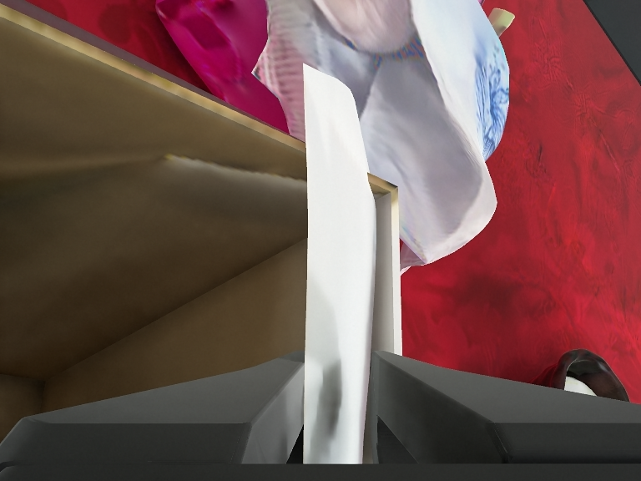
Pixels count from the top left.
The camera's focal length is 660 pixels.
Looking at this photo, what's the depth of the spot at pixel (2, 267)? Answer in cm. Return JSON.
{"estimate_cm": 20.4}
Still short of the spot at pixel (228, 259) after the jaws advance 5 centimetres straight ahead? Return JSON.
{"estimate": true}
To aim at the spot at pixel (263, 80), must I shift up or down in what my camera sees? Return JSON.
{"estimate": "up"}
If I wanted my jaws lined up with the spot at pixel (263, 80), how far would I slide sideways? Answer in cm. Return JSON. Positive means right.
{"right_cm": -3.3}
